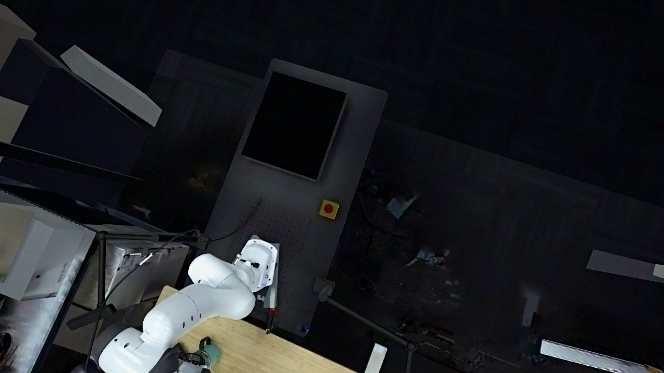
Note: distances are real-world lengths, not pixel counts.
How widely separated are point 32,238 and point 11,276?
16.7cm

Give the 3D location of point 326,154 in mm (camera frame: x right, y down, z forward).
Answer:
(-25, -146, 1544)

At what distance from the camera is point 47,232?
137.1cm

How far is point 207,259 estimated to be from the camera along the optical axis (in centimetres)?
112.5

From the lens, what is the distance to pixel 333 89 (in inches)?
61.12

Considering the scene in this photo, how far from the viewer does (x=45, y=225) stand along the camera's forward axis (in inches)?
54.21

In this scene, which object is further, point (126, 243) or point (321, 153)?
point (126, 243)

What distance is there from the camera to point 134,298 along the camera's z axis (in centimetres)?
192.1

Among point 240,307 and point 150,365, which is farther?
point 240,307

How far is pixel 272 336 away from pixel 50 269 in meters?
0.969

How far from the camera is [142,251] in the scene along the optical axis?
186.2cm

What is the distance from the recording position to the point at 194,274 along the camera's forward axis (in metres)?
1.102

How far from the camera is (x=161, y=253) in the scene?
203.1 centimetres

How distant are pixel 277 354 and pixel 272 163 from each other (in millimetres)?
852

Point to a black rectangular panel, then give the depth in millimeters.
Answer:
(282,132), 1537 millimeters

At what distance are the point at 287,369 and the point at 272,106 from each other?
3.862 ft

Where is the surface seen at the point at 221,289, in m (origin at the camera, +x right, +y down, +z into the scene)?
(-0.335, 0.315, 1.042)

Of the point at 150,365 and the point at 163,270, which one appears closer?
the point at 150,365
